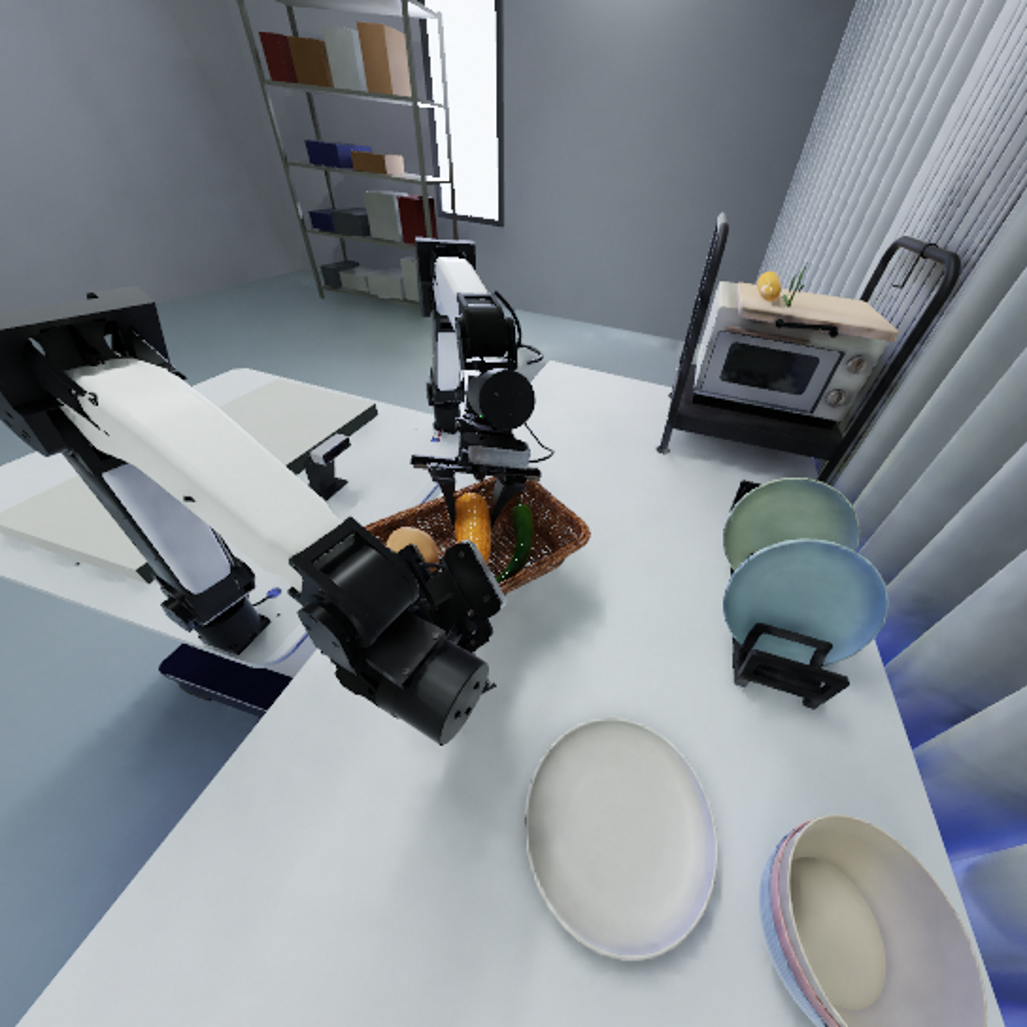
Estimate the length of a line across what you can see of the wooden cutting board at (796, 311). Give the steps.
Physical span ~ 27.7 cm
Opposite edges: (738, 302), (892, 326)
Apparent span = sqrt((892 - 738)**2 + (326 - 302)**2) = 156 px
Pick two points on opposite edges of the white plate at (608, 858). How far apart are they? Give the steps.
Physical span ~ 19.2 cm
Opposite edges: (525, 839), (717, 839)
Apparent span = 717 - 525 = 192 px
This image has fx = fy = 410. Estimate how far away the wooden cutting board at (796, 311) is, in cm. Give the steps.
Distance = focal length * physical span / apparent span = 410 * 27.7 / 156 = 72.8 cm
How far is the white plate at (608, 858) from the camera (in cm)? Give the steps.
Distance = focal length * physical span / apparent span = 410 * 19.2 / 192 = 41.0 cm
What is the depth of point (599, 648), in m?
0.578
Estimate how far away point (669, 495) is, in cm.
86.1
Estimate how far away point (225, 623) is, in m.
0.505
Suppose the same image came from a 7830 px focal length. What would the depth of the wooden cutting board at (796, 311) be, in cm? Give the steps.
Distance = focal length * physical span / apparent span = 7830 * 27.7 / 156 = 1390.3 cm
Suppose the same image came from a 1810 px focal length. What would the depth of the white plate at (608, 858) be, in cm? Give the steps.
Distance = focal length * physical span / apparent span = 1810 * 19.2 / 192 = 181.0 cm
